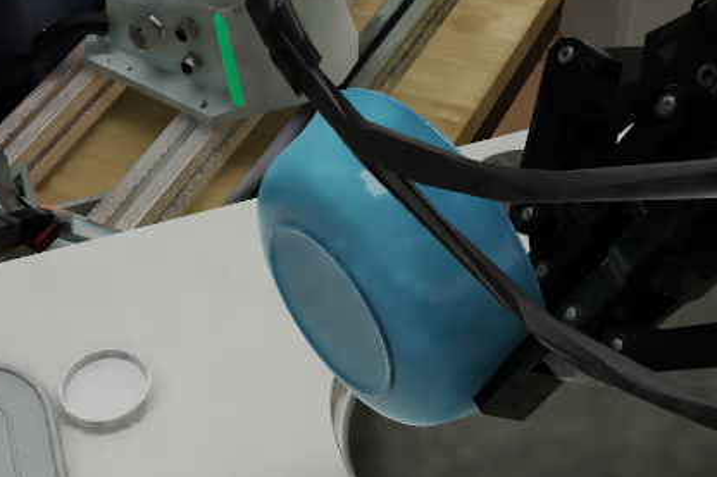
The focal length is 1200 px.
- The lid less wide than 0.03 meters?
A: Yes
B: No
- B
- Checking: how far is the lid from my camera right now?
A: 0.890 meters
B: 1.431 meters
C: 0.554 meters
- C
